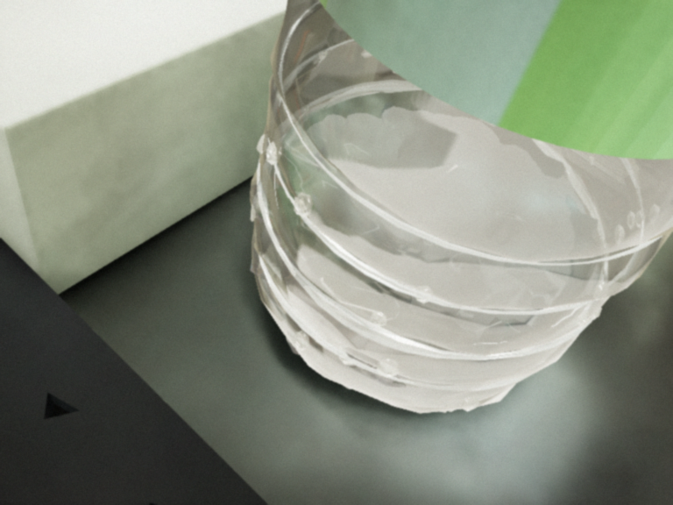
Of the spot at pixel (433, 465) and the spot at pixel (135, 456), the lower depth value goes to the spot at pixel (135, 456).
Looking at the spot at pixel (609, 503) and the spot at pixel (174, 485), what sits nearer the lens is the spot at pixel (174, 485).
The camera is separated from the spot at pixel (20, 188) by 11cm.
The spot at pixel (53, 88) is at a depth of 10cm.
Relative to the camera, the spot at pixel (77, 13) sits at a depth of 12cm.
